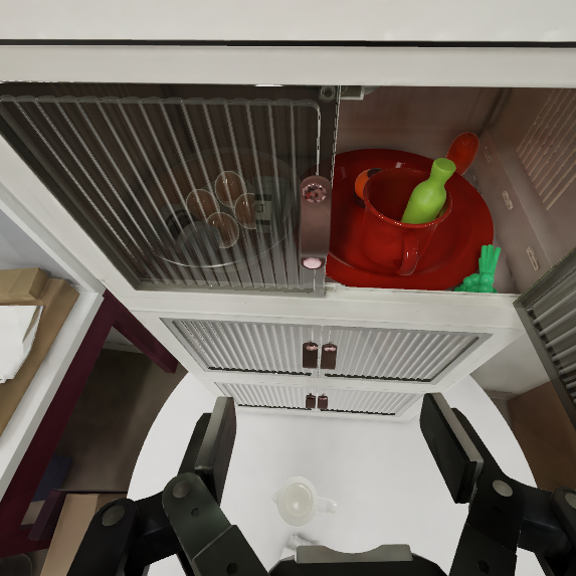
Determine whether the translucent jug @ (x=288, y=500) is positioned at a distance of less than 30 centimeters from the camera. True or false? False
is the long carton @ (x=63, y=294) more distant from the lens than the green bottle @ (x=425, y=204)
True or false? True
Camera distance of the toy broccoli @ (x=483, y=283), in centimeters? 31.5
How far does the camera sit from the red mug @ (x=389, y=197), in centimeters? 37.8
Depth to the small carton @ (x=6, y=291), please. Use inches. 35.3
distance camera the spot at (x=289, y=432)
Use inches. 31.2
